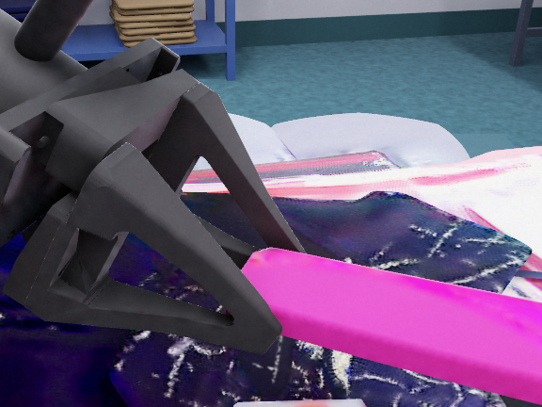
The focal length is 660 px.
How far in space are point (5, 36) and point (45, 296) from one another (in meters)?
0.085

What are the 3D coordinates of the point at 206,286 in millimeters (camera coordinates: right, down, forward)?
(-20, 26, 206)

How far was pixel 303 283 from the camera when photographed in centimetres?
22.3

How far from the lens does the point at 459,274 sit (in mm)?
407

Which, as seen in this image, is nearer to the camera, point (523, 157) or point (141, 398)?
point (141, 398)

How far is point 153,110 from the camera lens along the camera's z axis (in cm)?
21.6

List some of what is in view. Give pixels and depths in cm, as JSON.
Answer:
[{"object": "pink rectangular block", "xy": [442, 322], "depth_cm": 20.6}]

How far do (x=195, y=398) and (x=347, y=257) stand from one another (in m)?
0.155

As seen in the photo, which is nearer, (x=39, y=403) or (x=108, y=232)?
(x=108, y=232)

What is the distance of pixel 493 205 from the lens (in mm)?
513

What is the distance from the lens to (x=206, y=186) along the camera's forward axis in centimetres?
52.8

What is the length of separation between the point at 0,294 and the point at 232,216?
158mm

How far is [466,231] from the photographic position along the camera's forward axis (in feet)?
1.491

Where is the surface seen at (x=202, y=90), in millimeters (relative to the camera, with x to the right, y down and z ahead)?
(-25, -41, 240)

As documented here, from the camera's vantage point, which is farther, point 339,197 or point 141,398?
point 339,197

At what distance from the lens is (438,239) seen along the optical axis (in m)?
0.442

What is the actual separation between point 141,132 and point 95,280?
5.0cm

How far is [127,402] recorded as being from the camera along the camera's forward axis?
0.292 meters
